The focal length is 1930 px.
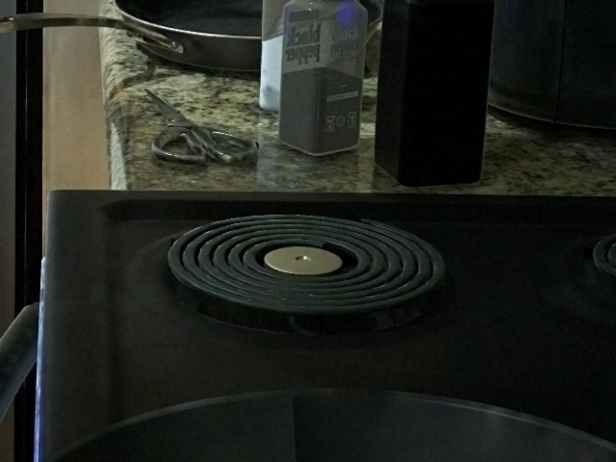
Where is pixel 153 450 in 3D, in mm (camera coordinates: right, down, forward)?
(-70, 100, 873)

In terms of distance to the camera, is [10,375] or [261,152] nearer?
[10,375]

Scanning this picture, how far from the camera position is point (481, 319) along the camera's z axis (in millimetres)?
1166

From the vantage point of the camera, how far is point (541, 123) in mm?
1736

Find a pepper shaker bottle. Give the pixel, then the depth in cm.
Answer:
(321, 32), 157.5 cm

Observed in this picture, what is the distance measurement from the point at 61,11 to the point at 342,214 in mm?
878

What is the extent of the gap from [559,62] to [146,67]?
416 mm

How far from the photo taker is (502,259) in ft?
4.152

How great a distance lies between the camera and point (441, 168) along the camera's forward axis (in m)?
1.548

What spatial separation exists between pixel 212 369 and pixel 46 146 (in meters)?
1.131

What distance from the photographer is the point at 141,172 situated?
5.087ft

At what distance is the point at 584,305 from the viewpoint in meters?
1.196

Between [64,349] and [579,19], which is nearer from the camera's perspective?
[64,349]

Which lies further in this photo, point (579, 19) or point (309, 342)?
point (579, 19)

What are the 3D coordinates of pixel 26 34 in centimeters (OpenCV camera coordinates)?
(-31.6, -22.1, 216.2)

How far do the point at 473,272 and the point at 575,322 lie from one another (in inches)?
3.71

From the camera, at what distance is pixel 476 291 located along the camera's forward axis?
1.209 meters

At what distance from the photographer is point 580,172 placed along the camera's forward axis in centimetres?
161.1
